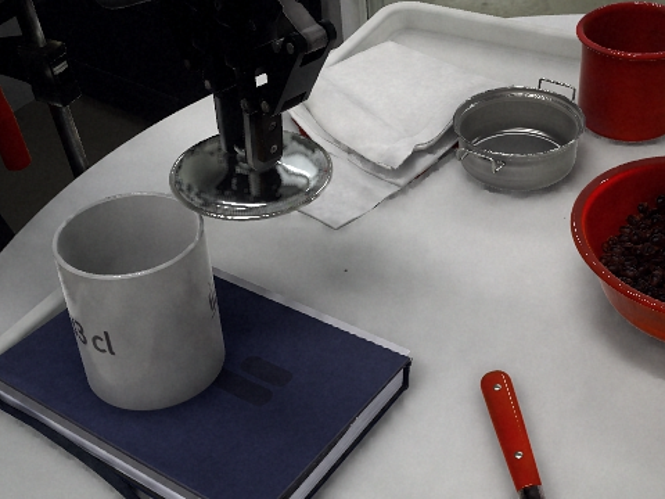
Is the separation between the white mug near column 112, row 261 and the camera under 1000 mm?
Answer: yes
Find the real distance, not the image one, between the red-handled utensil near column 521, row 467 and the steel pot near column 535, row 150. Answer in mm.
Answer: The actual distance between the red-handled utensil near column 521, row 467 and the steel pot near column 535, row 150 is close to 322 mm.
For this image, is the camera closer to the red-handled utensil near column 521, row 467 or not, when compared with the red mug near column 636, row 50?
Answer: yes
